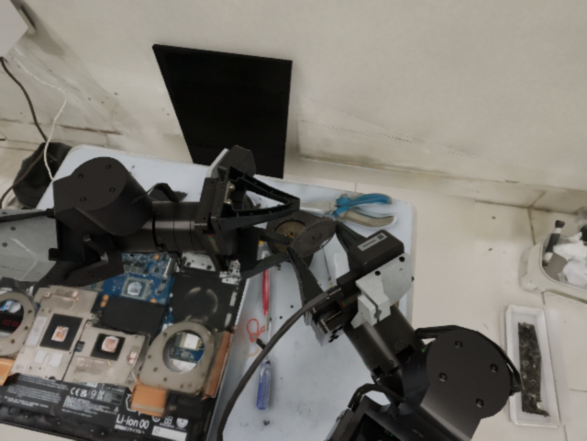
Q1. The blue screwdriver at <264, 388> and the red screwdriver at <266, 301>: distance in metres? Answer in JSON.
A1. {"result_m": 0.114}

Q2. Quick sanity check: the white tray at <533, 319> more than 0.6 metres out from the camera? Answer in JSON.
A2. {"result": true}

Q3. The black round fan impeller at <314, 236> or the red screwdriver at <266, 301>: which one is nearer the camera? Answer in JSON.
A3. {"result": "black round fan impeller"}

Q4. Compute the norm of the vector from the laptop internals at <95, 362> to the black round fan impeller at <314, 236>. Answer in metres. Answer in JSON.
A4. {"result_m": 0.322}

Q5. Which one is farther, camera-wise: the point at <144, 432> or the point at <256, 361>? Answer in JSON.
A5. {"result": "point at <144, 432>"}

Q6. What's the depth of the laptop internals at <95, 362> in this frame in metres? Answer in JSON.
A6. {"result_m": 0.480}

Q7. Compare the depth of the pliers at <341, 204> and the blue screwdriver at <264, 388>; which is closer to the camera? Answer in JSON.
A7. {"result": "blue screwdriver"}

